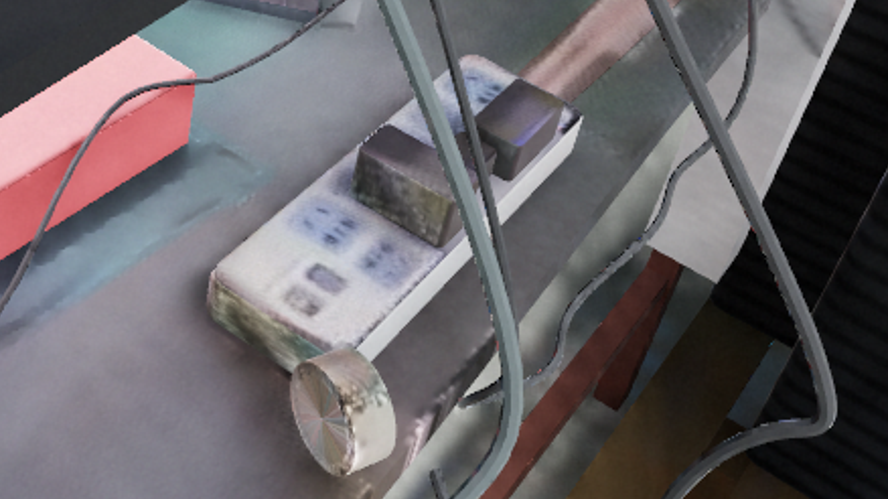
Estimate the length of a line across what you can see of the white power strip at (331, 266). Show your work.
Physical size ≈ 9.5 cm
Edges: (282, 209), (393, 338)
Size in the image = √((393 - 282)² + (338 - 209)²) = 170 px
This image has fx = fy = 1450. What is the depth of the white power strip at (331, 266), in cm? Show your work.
Distance from the camera = focal length × physical size / size in the image = 1450 × 9.5 / 170 = 81.0 cm
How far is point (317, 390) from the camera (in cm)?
70.0
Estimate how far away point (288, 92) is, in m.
0.948
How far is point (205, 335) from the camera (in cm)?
77.2
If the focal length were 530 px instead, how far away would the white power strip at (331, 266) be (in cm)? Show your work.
Distance from the camera = focal length × physical size / size in the image = 530 × 9.5 / 170 = 29.6 cm
